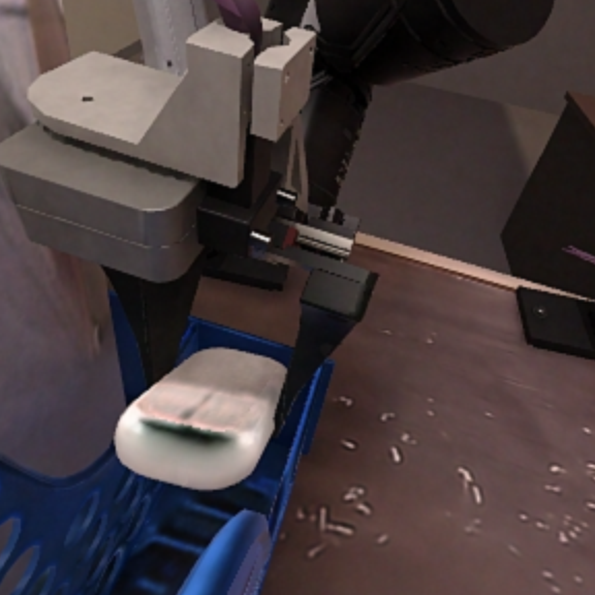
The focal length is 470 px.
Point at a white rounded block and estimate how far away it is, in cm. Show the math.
Pixel: (207, 432)
Edge pixels: (136, 400), (271, 433)
Apparent size = sqrt((271 - 136)^2 + (433 - 400)^2) = 139 px
Physical size ≈ 5.9 cm
Distance from the camera = focal length * physical size / apparent size = 470 * 5.9 / 139 = 19.9 cm
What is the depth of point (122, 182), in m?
0.097
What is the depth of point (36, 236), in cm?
10.7
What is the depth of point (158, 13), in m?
0.354
